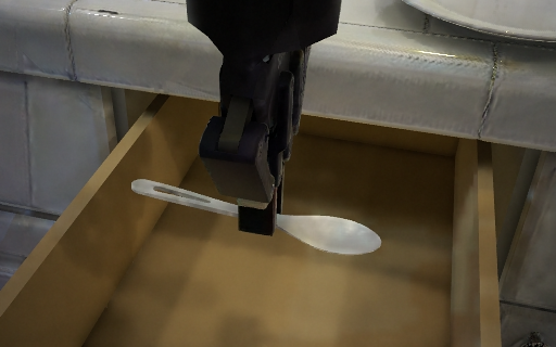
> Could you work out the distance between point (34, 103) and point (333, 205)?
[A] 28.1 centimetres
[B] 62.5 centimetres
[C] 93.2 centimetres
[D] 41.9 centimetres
[A] 28.1 centimetres
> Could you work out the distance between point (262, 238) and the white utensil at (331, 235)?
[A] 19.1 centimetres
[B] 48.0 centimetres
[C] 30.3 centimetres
[A] 19.1 centimetres
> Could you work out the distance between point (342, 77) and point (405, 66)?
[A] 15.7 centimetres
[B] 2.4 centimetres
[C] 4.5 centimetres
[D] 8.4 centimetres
[C] 4.5 centimetres
